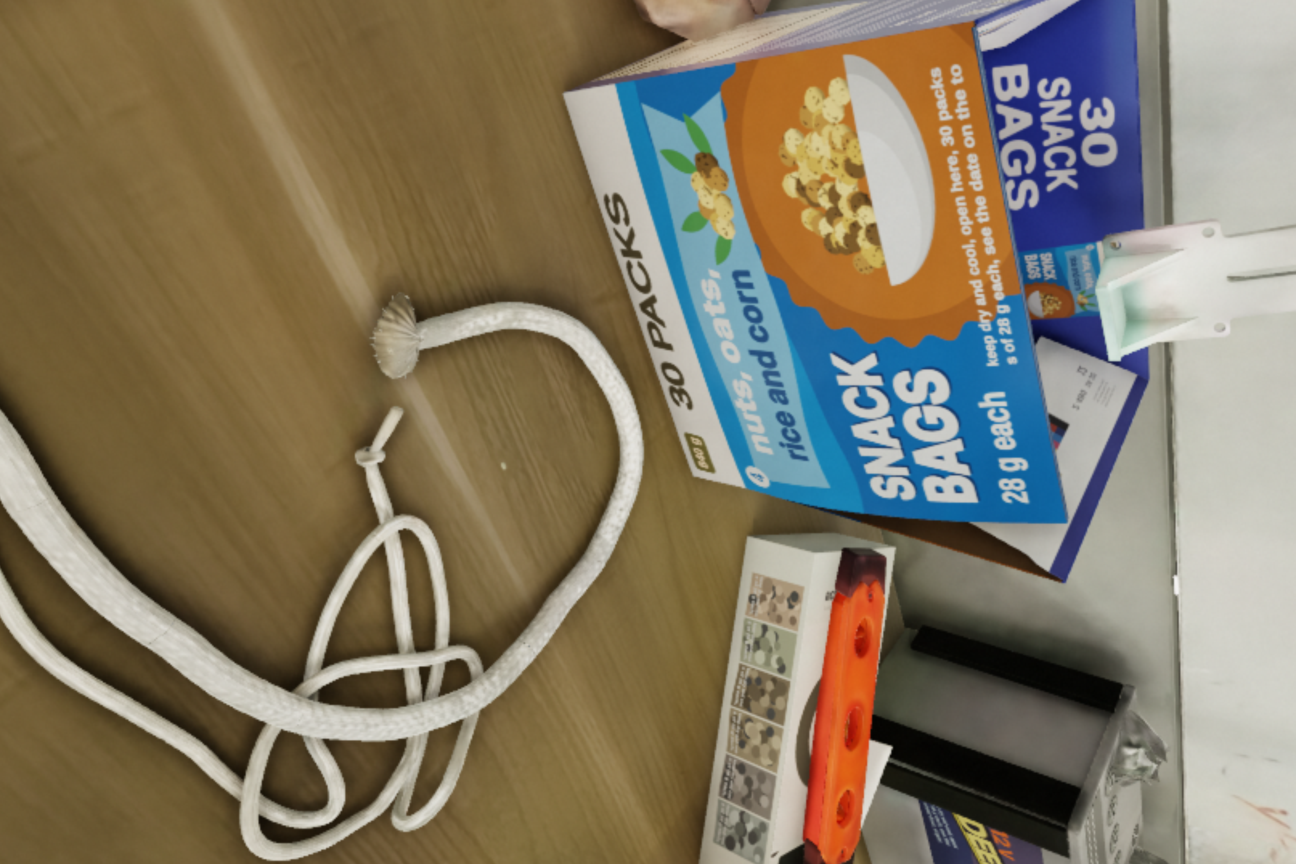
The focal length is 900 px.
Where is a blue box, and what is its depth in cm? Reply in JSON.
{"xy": [827, 362], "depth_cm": 43.8}
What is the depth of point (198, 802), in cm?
35.3
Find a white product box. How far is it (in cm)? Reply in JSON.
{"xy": [768, 765], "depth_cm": 58.9}
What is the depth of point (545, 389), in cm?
46.5
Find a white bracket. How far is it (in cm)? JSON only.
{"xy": [1150, 280], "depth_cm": 43.3}
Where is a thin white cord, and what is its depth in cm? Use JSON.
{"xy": [82, 680], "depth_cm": 30.9}
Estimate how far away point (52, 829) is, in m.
0.32
